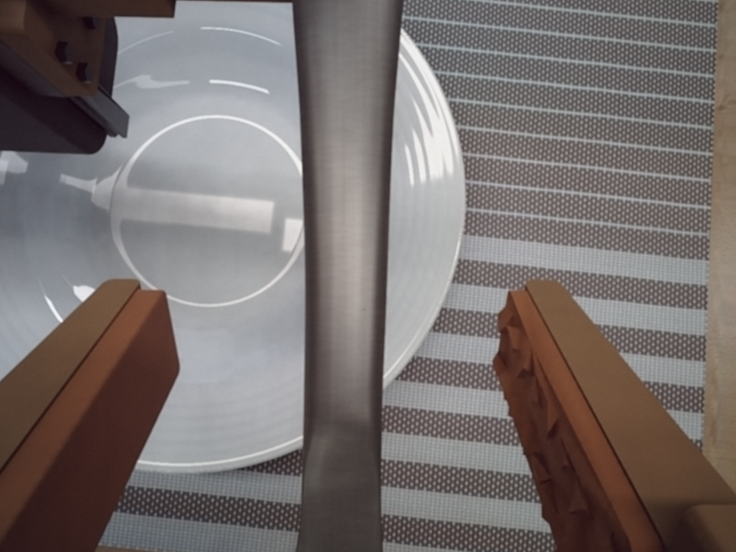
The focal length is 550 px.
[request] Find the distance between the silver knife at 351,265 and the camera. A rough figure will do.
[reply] 8 cm
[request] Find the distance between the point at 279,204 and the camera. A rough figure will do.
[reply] 24 cm
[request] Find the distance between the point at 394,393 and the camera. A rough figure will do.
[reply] 24 cm
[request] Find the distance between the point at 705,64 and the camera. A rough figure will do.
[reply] 26 cm
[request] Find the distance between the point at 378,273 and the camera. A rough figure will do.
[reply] 8 cm
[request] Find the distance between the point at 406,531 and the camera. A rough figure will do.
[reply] 23 cm
